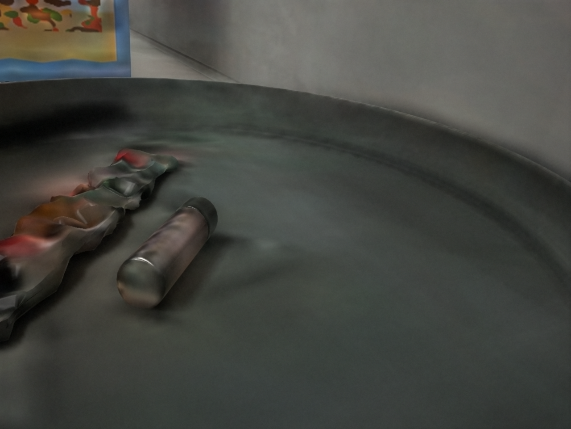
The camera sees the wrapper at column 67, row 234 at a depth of 141 millimetres.
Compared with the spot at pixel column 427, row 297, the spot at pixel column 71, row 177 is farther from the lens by 54 millimetres.
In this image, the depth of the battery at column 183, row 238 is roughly 137 millimetres.
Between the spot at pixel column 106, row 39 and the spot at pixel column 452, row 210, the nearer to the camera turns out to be the spot at pixel column 452, row 210.
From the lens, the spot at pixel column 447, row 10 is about 219 millimetres away.
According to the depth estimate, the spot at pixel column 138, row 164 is 208 millimetres from the camera.
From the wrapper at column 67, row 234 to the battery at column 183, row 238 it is 36 millimetres.
